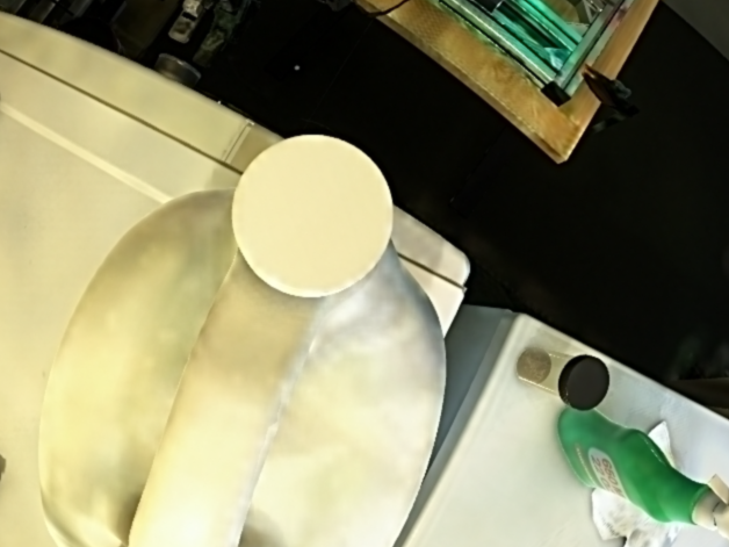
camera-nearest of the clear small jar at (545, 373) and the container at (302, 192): The container
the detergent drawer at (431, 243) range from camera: 36 centimetres
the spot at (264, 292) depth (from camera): 11 centimetres
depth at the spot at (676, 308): 153 centimetres
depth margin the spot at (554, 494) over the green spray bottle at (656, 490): 14 centimetres
